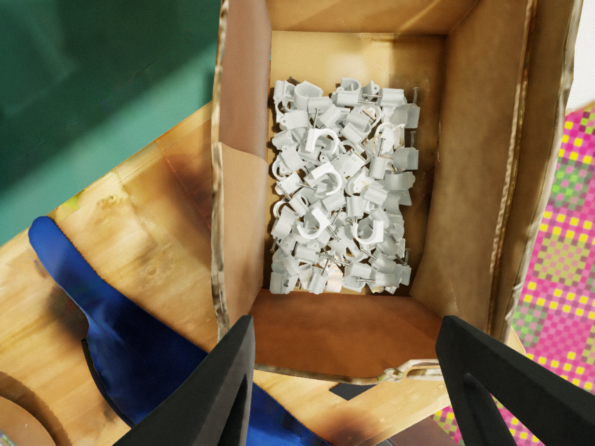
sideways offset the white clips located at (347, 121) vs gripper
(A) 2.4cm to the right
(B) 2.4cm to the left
A
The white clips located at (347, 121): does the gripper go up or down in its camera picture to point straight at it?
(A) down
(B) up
B
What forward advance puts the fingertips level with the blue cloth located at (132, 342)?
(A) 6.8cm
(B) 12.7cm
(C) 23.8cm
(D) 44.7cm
B
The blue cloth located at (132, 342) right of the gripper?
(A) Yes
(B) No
B
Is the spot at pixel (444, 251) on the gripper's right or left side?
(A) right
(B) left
A
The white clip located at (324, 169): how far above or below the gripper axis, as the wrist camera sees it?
0.4cm up
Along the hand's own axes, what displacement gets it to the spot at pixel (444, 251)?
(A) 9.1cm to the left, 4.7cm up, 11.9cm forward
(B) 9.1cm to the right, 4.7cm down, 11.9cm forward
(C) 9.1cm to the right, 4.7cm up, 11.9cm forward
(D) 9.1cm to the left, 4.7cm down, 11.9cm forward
B
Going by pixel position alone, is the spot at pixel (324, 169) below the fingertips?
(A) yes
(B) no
B
